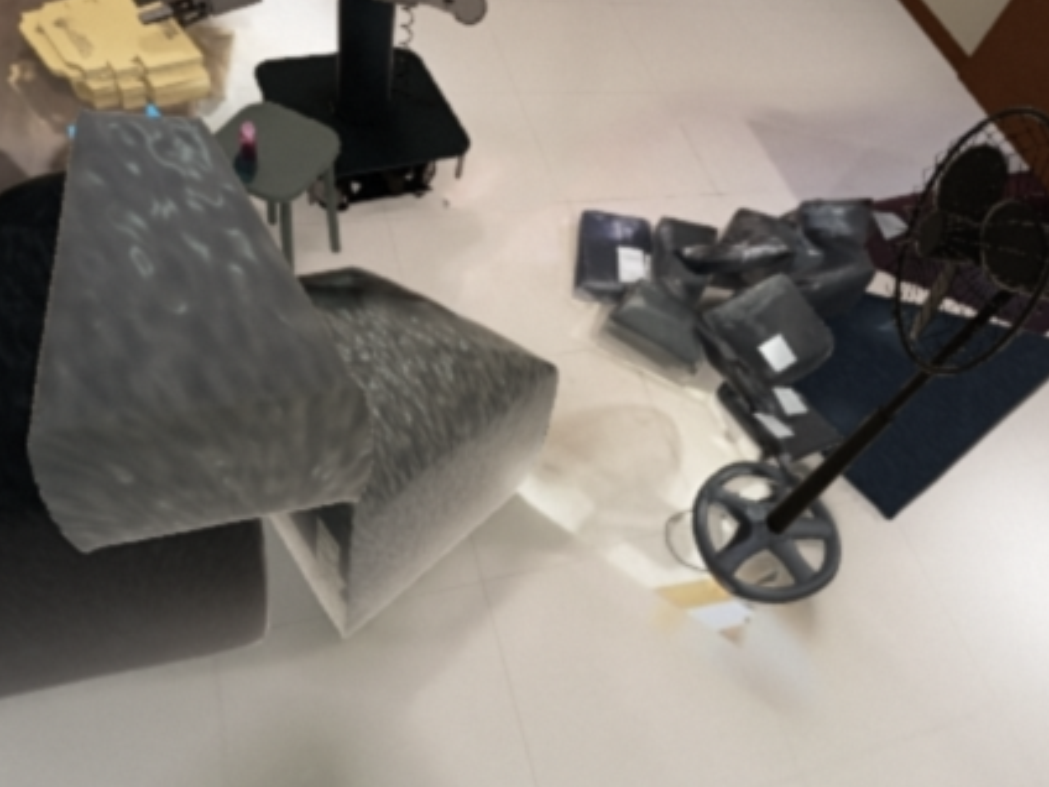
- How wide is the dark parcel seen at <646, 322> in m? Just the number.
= 0.26
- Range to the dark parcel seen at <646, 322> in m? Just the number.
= 2.41
